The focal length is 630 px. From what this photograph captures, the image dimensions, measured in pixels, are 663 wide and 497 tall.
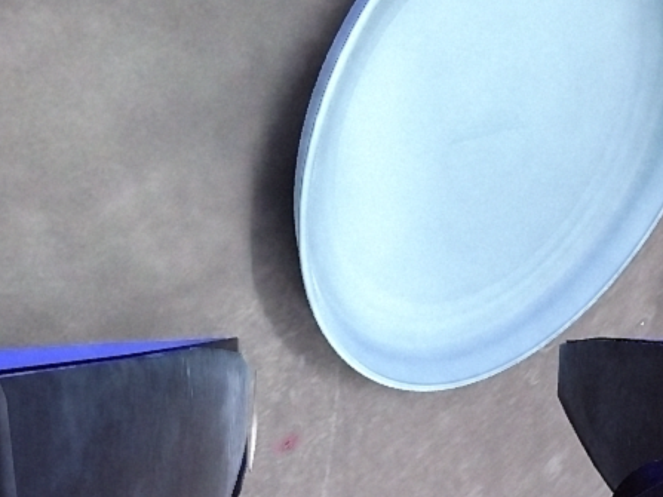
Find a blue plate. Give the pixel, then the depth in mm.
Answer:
[599, 30], 242 mm

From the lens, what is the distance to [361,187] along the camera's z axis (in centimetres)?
21.4

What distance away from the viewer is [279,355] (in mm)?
237

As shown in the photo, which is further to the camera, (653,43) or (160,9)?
(653,43)

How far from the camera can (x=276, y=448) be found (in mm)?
262

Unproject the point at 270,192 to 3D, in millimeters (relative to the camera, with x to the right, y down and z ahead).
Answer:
(-20, -18, 200)

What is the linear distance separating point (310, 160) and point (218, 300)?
67mm

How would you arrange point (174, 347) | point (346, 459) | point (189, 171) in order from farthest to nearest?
point (346, 459) → point (189, 171) → point (174, 347)

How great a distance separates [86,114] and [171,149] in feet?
0.082

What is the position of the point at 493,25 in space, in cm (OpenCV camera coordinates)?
(5.4, -7.4, 21.2)

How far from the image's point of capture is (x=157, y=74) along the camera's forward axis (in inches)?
6.44

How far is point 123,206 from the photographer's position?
176 millimetres

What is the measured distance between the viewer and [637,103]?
273 mm

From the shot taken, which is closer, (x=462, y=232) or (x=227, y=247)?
(x=227, y=247)

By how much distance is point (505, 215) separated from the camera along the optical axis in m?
0.264

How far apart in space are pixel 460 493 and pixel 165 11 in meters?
0.319

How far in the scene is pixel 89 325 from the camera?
187 mm

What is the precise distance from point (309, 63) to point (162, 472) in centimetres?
15.1
